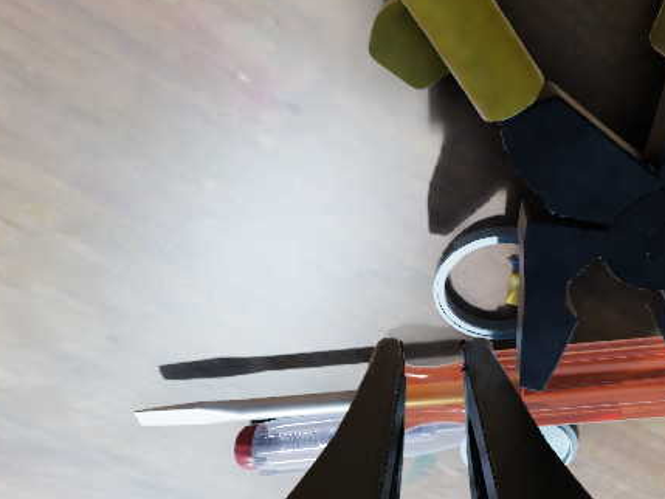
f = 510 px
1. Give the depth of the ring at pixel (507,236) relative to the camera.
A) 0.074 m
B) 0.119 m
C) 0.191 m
B)
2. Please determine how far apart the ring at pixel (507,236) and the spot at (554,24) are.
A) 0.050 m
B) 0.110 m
A)
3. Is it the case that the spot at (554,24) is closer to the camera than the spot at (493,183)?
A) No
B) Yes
B)
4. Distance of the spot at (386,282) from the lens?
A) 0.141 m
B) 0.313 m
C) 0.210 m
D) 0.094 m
A)
